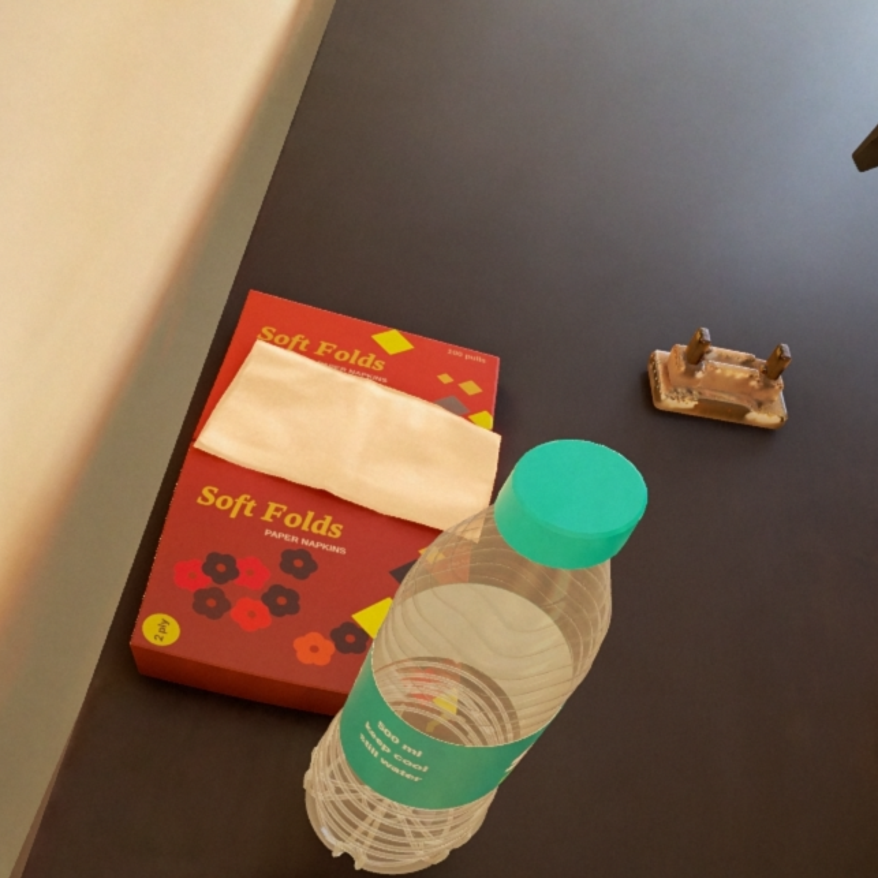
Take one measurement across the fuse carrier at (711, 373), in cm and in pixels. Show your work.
Physical span ≈ 7.4 cm
Endpoints: (648, 363), (783, 386)
Apparent span = √((783 - 648)² + (386 - 363)²) = 137 px
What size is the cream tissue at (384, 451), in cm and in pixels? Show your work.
Physical span ≈ 13.1 cm
Endpoints: (224, 393), (491, 490)
Apparent span = √((491 - 224)² + (490 - 393)²) = 284 px
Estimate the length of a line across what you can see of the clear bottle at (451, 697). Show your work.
Physical span ≈ 5.7 cm
Endpoints: (367, 653), (535, 741)
Apparent span = √((535 - 367)² + (741 - 653)²) = 190 px
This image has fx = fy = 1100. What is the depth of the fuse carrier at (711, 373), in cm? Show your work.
Distance = focal length · physical span / apparent span = 1100 · 7.4 / 137 = 59.4 cm
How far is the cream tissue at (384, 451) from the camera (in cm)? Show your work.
Distance = focal length · physical span / apparent span = 1100 · 13.1 / 284 = 50.7 cm
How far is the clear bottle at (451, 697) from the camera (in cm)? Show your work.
Distance = focal length · physical span / apparent span = 1100 · 5.7 / 190 = 33.0 cm
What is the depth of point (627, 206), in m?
0.705
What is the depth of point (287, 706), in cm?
44.8
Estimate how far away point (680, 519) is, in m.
0.557
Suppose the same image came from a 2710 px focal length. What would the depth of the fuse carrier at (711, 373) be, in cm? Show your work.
Distance = focal length · physical span / apparent span = 2710 · 7.4 / 137 = 146.4 cm
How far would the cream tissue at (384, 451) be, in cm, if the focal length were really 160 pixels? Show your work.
Distance = focal length · physical span / apparent span = 160 · 13.1 / 284 = 7.4 cm
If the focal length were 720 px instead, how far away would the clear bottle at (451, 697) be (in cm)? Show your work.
Distance = focal length · physical span / apparent span = 720 · 5.7 / 190 = 21.6 cm
